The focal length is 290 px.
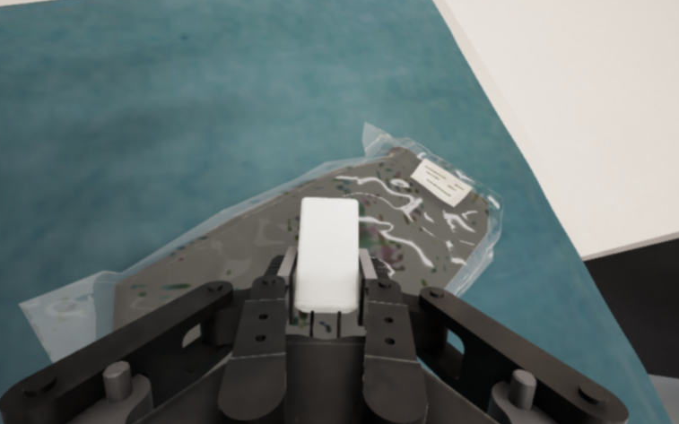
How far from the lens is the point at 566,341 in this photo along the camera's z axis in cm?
19.7

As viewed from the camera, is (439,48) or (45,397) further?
(439,48)

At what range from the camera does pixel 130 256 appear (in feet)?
0.66

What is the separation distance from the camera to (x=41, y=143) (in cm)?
22.6

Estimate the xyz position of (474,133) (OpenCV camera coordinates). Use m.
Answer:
(0.115, -0.068, 0.253)

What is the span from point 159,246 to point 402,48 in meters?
0.27

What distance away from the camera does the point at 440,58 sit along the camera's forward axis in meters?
0.28

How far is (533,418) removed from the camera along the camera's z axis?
6.9cm

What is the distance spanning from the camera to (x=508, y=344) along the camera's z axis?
82mm

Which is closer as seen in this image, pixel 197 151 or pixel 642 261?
pixel 197 151

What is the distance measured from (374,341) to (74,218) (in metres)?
0.24

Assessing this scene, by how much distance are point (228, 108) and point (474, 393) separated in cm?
25.2

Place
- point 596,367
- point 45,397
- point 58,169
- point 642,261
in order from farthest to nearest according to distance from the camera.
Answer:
point 642,261 → point 58,169 → point 596,367 → point 45,397

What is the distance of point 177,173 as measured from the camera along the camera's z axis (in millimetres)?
224

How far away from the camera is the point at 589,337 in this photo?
0.20 m

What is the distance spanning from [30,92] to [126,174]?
12.0 centimetres

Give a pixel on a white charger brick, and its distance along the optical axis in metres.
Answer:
[335,232], 0.133 metres

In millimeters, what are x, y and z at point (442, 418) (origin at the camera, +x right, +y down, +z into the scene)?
(21, 42, 60)
